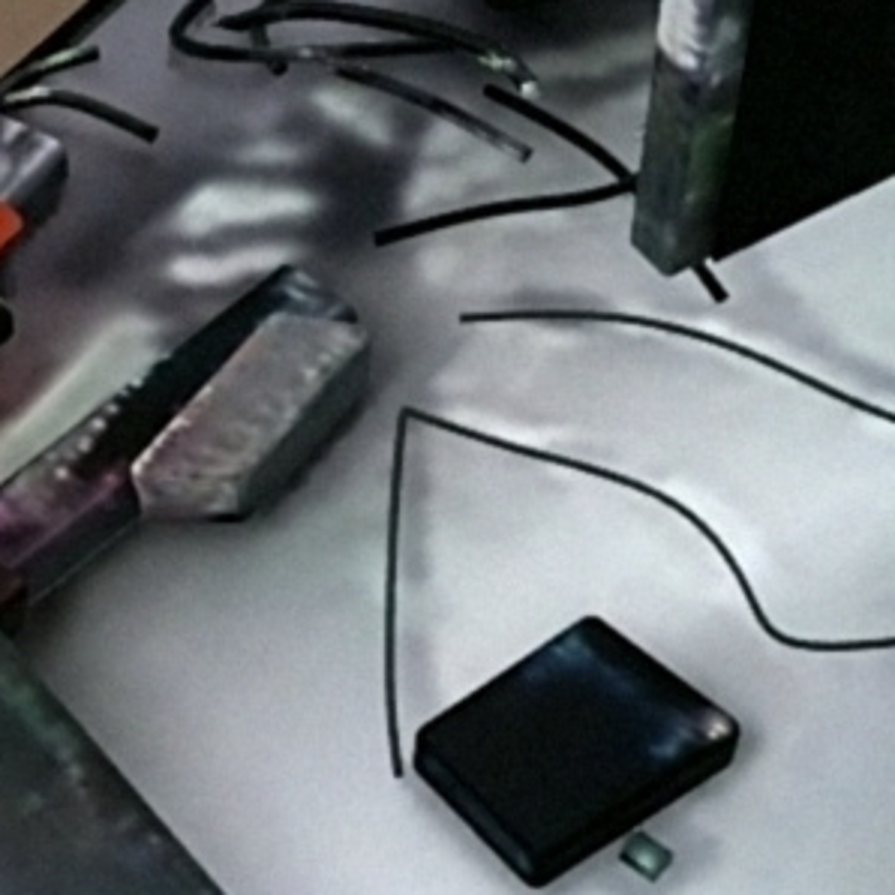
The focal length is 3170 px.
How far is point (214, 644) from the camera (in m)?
0.894
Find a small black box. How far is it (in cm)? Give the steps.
Pixel: (650, 737)
Edge pixels: (462, 820), (679, 676)
Size in pixels = sqrt((679 - 462)^2 + (820 - 676)^2) = 260 px
True size ≈ 7.2 cm
Depth = focal length * true size / size in pixels = 3170 * 7.2 / 260 = 87.8 cm
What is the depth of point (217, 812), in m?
0.860
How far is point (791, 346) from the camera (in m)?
0.949
